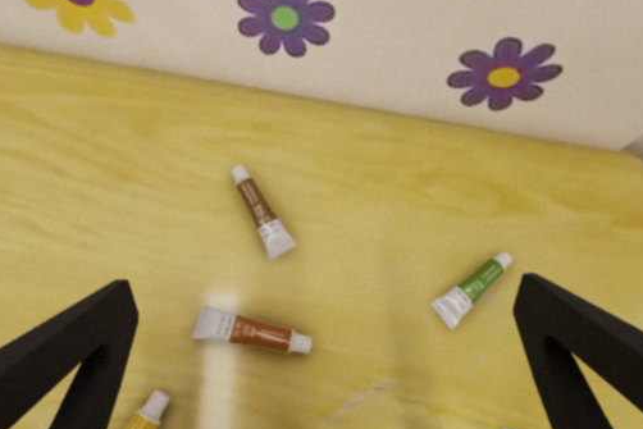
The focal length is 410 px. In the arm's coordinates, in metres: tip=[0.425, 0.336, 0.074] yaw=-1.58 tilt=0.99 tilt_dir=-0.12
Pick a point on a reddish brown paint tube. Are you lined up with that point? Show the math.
Reddish brown paint tube: at (240, 333)
Where the gripper would land if lowered straight down: (282, 345)
Offset right in the picture ≈ -0.023 m
Offset up in the picture ≈ 0.006 m
Picture right, in the arm's axes = (cos(yaw), sin(yaw)) = (cos(-1.58), sin(-1.58)) = (-0.009, -1.000)
Picture up, in the arm's axes = (-sin(yaw), cos(yaw)) = (1.000, -0.009)
Move = offset right · picture right + offset up · picture up = -0.023 · (-0.009, -1.000) + 0.006 · (1.000, -0.009) = (0.006, 0.023) m
Target = tip + move = (0.425, 0.336) + (0.006, 0.023) = (0.431, 0.359) m
Length of the move = √(0.006² + 0.023²) = 0.024 m
Lined up (within 0.02 m)? 0.024 ≥ 0.02, so no
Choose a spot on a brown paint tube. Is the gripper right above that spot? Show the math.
Brown paint tube: at (268, 217)
Where the gripper would land if lowered straight down: (282, 345)
Offset right in the picture ≈ -0.011 m
Offset up in the picture ≈ 0.075 m
Picture right, in the arm's axes = (cos(yaw), sin(yaw)) = (cos(-1.58), sin(-1.58)) = (-0.009, -1.000)
Picture up, in the arm's axes = (-sin(yaw), cos(yaw)) = (1.000, -0.009)
Move = offset right · picture right + offset up · picture up = -0.011 · (-0.009, -1.000) + 0.075 · (1.000, -0.009) = (0.075, 0.010) m
Target = tip + move = (0.425, 0.336) + (0.075, 0.010) = (0.500, 0.346) m
Length of the move = √(0.075² + 0.010²) = 0.076 m
Lined up (within 0.02 m)? 0.076 ≥ 0.02, so no
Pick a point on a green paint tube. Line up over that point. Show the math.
Green paint tube: at (454, 314)
Where the gripper would land if lowered straight down: (282, 345)
Offset right in the picture ≈ 0.106 m
Offset up in the picture ≈ 0.018 m
Picture right, in the arm's axes = (cos(yaw), sin(yaw)) = (cos(-1.58), sin(-1.58)) = (-0.009, -1.000)
Picture up, in the arm's axes = (-sin(yaw), cos(yaw)) = (1.000, -0.009)
Move = offset right · picture right + offset up · picture up = 0.106 · (-0.009, -1.000) + 0.018 · (1.000, -0.009) = (0.017, -0.106) m
Target = tip + move = (0.425, 0.336) + (0.017, -0.106) = (0.442, 0.230) m
Length of the move = √(0.017² + (-0.106)²) = 0.107 m
Lined up already (within 0.02 m)? 0.107 ≥ 0.02, so no
